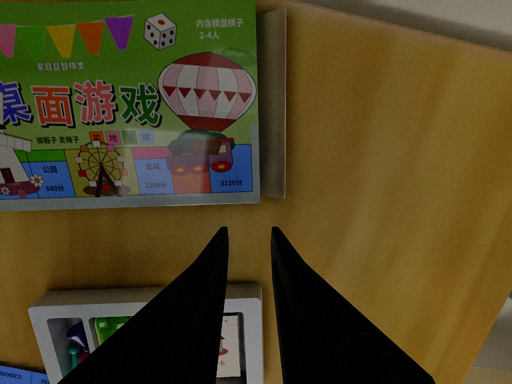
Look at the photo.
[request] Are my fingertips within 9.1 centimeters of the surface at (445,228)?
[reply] no
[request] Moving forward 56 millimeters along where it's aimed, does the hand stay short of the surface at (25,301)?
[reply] no
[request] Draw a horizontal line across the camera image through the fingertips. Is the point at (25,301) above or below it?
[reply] below
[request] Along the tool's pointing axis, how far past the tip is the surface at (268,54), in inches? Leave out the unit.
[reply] 3.4
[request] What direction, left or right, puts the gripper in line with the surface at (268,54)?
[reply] right
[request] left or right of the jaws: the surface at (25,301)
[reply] left
